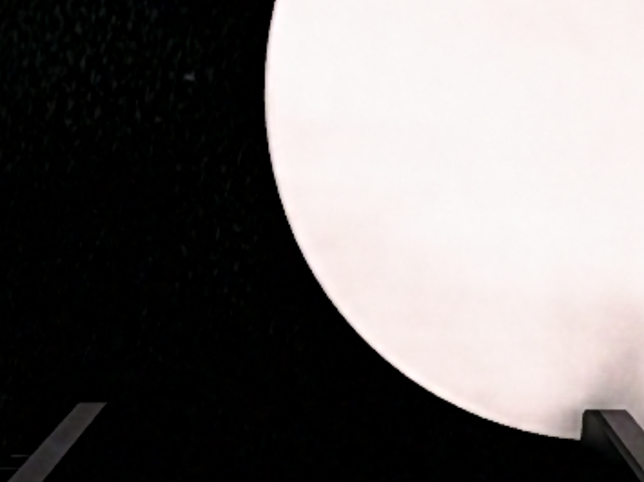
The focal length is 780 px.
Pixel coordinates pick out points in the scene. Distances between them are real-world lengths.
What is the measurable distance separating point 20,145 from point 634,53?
0.357ft

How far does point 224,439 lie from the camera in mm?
153

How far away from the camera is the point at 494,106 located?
13.2 cm

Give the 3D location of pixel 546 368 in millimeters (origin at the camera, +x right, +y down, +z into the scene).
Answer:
(41, 23, 140)

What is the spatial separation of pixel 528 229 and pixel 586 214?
0.010m

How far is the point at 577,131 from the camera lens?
0.432 feet

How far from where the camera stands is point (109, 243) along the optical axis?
0.480 feet

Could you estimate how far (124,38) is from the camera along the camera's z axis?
5.47 inches

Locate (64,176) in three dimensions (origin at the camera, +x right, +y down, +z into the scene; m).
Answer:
(-0.047, -0.012, 0.144)

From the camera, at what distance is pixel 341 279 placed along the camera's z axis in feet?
0.455

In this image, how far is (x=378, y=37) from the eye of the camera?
13.0 cm

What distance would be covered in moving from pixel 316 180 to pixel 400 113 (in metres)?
0.018

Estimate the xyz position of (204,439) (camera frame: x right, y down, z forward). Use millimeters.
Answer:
(-23, 39, 153)

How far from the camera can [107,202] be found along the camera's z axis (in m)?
0.145

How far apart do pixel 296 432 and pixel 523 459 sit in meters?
0.045

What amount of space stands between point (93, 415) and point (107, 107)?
0.179 feet

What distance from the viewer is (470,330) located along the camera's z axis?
0.457 ft
